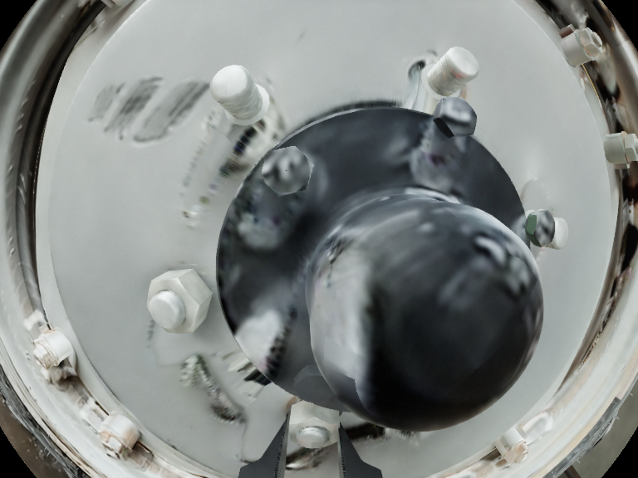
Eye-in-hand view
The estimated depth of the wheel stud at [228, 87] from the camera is 5.8 cm.
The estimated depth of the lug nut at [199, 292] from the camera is 7.8 cm.
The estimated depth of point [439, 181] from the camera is 6.0 cm.
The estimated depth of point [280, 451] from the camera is 6.5 cm.
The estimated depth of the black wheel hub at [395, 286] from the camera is 3.0 cm.
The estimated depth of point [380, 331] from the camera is 3.0 cm.
